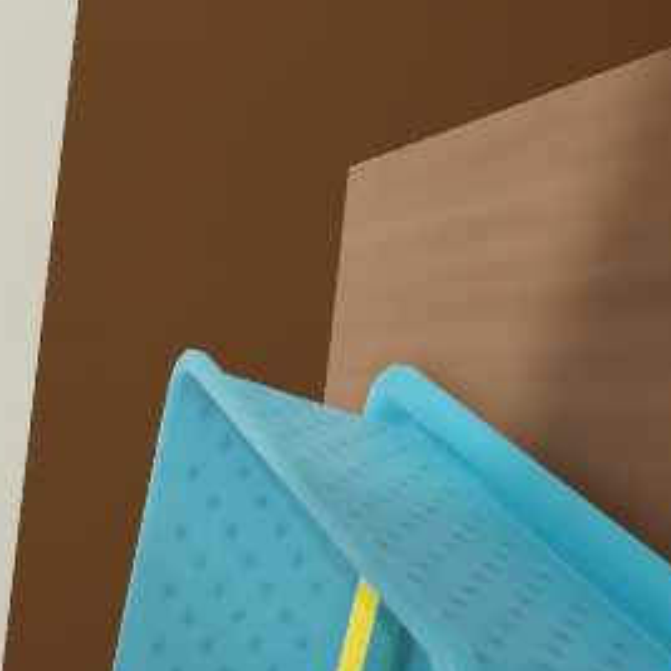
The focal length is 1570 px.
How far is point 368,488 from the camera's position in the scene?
1.351ft

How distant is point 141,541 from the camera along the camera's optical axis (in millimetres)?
510

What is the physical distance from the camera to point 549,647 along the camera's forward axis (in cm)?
33.4

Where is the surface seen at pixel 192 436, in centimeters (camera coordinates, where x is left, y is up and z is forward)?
(4.6, -3.3, 50.4)

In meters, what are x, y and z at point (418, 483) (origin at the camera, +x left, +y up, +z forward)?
(-0.023, -0.042, 0.439)

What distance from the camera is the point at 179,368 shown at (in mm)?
494

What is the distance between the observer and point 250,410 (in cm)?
43.4

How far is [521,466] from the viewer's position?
42.9cm

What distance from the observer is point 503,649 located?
32.1 centimetres

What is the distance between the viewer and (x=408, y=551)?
1.203 feet

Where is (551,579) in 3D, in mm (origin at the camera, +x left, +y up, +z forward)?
(-53, -60, 389)

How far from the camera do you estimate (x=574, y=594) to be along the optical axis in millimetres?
383
